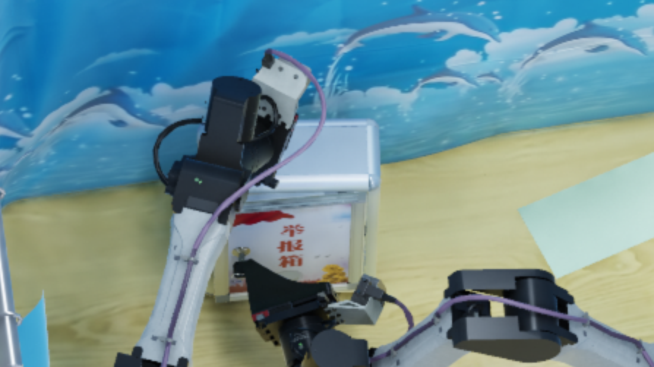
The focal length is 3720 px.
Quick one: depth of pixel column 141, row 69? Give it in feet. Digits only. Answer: 14.5
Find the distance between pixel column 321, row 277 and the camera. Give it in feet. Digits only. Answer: 15.1
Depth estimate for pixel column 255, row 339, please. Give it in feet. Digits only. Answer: 15.1
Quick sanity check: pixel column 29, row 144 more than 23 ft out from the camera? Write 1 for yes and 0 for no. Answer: 0
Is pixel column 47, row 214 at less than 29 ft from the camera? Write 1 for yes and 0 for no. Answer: 1
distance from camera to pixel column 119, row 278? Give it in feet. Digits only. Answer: 15.2
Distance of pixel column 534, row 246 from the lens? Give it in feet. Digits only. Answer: 15.4
